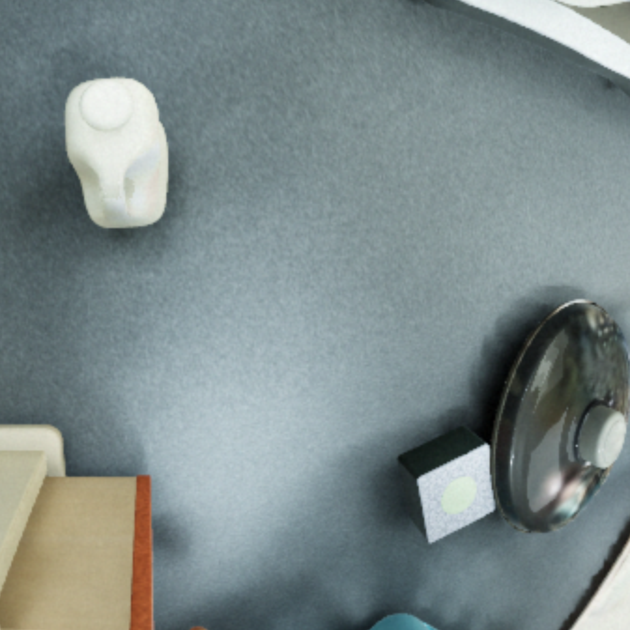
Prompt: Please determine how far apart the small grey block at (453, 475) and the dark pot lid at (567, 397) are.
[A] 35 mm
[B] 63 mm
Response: [B]

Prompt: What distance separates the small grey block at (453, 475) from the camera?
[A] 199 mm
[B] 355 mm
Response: [A]

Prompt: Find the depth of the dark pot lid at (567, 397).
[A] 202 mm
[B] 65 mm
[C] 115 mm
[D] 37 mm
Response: [A]

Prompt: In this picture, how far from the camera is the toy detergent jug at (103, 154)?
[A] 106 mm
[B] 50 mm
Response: [A]

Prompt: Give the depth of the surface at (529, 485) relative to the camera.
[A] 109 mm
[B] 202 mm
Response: [B]

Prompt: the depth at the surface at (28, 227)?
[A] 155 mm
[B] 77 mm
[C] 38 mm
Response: [A]

